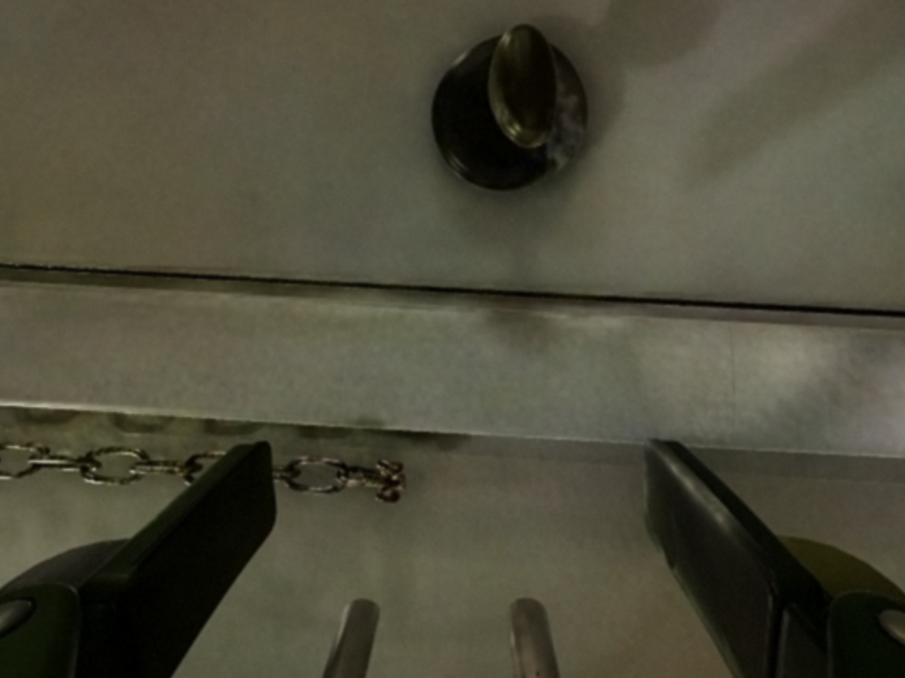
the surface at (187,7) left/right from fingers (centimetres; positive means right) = -10.0
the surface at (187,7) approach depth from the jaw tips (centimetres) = 6.8
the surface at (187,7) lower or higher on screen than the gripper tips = higher
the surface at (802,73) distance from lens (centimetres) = 14.4
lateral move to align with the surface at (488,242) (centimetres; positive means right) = 1.0
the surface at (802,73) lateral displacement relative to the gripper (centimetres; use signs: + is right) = 12.3
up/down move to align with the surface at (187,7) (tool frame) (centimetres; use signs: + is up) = 13.7
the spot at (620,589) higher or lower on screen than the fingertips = lower
